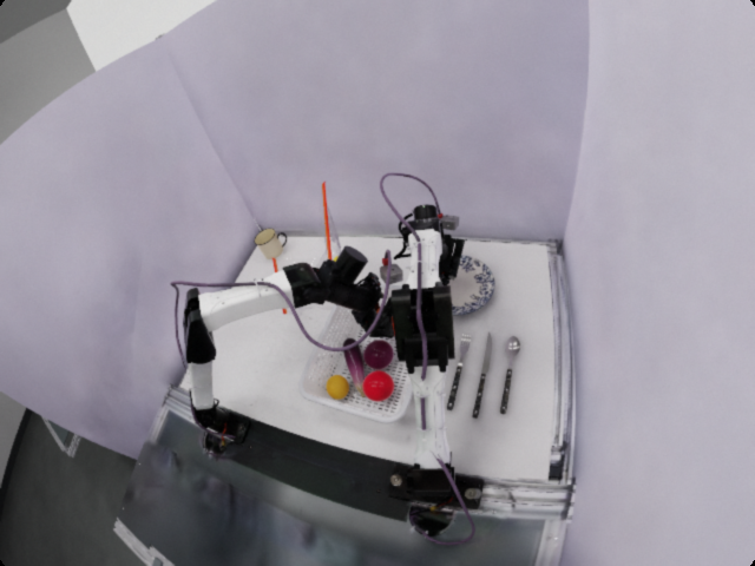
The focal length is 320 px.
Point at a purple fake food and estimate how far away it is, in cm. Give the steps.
Location: (376, 354)
Edge pixels: (368, 344), (389, 365)
Size in the image = √((389 − 368)² + (365 − 344)²) = 30 px
Real size ≈ 7.4 cm
Distance from the camera = focal length × real size / size in the image = 320 × 7.4 / 30 = 78.9 cm
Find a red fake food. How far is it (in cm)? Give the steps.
Location: (378, 382)
Edge pixels: (364, 393), (392, 379)
Size in the image = √((392 − 364)² + (393 − 379)²) = 31 px
Real size ≈ 7.3 cm
Distance from the camera = focal length × real size / size in the image = 320 × 7.3 / 31 = 75.4 cm
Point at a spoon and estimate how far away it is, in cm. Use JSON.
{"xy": [511, 351], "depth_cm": 75.6}
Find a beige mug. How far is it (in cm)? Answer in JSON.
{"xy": [268, 238], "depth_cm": 122.8}
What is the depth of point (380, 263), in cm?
105.9
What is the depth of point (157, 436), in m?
0.799
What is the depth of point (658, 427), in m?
0.272
